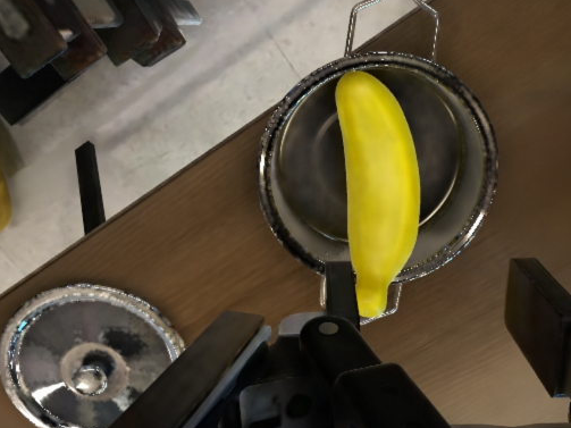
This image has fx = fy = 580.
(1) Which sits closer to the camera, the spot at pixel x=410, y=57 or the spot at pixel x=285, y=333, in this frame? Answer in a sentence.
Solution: Weighing the spot at pixel x=410, y=57 against the spot at pixel x=285, y=333 for camera distance, the nearer is the spot at pixel x=285, y=333.
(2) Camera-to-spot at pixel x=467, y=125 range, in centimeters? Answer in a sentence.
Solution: From where the picture was taken, the spot at pixel x=467, y=125 is about 24.7 cm away.
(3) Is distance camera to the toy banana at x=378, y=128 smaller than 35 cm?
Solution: yes
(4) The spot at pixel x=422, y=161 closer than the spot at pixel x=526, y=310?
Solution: no
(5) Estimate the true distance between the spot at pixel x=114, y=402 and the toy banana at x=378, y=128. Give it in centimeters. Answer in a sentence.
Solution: Between the spot at pixel x=114, y=402 and the toy banana at x=378, y=128, the distance is 20.0 cm.
